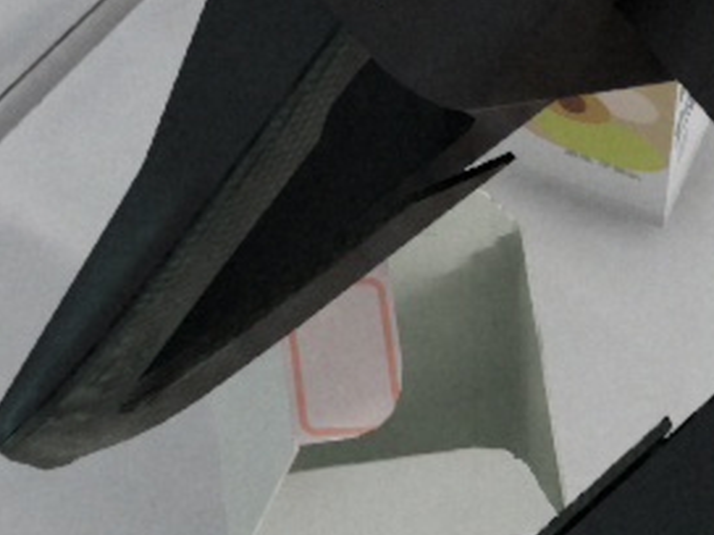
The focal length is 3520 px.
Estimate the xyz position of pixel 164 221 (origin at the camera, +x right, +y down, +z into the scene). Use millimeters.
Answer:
(-19, -4, 339)

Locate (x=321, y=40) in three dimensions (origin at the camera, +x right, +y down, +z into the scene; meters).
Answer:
(-0.003, -0.021, 0.327)

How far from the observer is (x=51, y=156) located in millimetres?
695

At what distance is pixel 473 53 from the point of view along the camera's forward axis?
0.25 m

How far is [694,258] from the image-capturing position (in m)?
0.68

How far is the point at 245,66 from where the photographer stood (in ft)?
1.09

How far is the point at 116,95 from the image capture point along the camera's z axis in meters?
0.70

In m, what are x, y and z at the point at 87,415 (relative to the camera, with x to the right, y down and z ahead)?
(-0.027, 0.015, 0.353)

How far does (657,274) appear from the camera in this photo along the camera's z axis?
2.231ft

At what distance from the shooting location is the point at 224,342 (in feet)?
1.18

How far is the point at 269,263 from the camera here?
364 mm

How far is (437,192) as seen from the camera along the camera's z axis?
36.8cm
